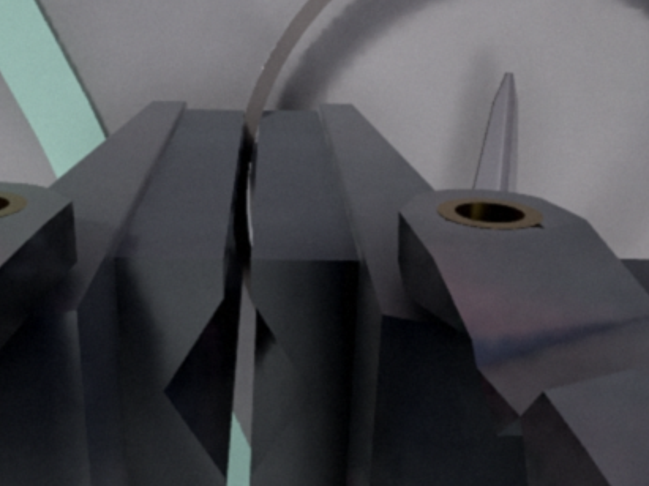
### What depth does the camera see the surface at [160, 450] at? [mm]
62

### Is the surface at [41, 128] at less than 300 mm from the camera? Write 1 for yes and 0 for no.
1

### Depth reading at the surface at [146, 142]? [mm]
86

### What's the 3D distance the surface at [146, 142] to the surface at [51, 67]? [mm]
39

### Tell me the distance from the camera to the surface at [51, 67]. [mm]
117

